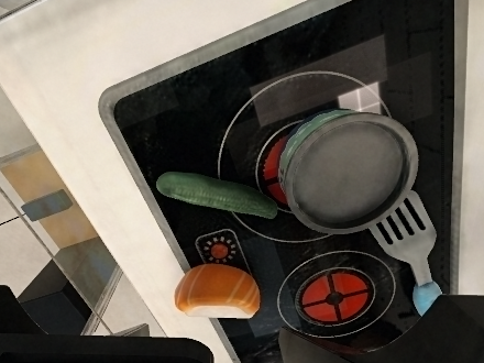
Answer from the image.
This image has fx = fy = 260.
Does the hand's line of travel pass the green vegetable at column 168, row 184 at a distance of 34 millimetres or less? Write 1 for yes and 0 for no.
0
In this wrist-cam shot, should you move up or down to point straight at the point at column 288, row 122? Reply in plain English.
In the wrist camera image, pointing straight at the point at column 288, row 122 requires the gripper to move up.
Say whether I should move up or down, in my camera's view, to point at the spatula. Reply in plain English.
For the jaws to point directly at the spatula, the camera frame direction is up.
